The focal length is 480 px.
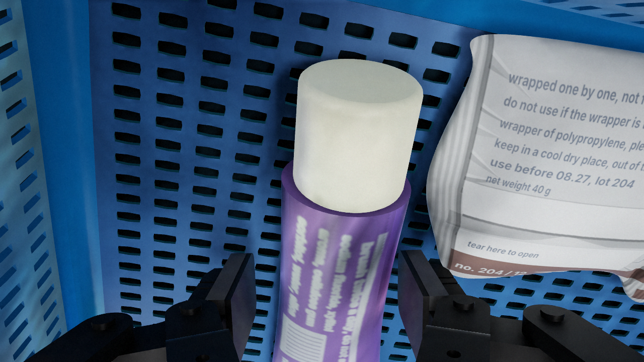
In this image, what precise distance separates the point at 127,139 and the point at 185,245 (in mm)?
42

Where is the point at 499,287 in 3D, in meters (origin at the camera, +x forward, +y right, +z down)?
(0.185, 0.068, 0.041)

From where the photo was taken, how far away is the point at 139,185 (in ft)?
0.50

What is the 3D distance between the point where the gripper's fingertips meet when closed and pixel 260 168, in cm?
4.3

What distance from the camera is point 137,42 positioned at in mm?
132

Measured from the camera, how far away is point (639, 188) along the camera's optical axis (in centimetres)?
13.2

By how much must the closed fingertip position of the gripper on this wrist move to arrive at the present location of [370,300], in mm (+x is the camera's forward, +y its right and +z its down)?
(-8, 13, 3)

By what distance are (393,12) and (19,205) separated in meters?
0.11

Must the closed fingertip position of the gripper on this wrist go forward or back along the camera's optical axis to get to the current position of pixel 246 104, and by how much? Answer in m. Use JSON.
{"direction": "back", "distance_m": 0.020}

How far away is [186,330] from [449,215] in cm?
7.9

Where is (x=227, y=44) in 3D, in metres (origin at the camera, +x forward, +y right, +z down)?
(0.127, -0.025, -0.036)

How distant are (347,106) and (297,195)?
3.2 cm

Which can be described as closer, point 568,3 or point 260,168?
point 568,3

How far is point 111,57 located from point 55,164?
38 millimetres

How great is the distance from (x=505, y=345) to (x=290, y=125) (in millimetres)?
83

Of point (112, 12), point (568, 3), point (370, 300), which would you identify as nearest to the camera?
point (568, 3)

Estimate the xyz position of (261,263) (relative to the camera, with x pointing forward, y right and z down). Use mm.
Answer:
(173, -21, 29)

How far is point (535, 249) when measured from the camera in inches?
5.72

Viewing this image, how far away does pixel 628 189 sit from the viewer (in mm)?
132

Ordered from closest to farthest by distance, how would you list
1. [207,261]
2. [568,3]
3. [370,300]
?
[568,3] → [370,300] → [207,261]

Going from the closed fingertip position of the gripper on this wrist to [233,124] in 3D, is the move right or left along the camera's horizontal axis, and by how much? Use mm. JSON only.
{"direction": "left", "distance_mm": 27}

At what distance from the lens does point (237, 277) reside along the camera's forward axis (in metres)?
0.14

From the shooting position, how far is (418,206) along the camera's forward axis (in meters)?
0.16

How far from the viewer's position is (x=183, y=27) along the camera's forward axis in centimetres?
13.0

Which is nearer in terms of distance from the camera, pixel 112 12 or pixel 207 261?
pixel 112 12

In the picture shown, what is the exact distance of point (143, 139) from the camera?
0.14 m

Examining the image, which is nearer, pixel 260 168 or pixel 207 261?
pixel 260 168
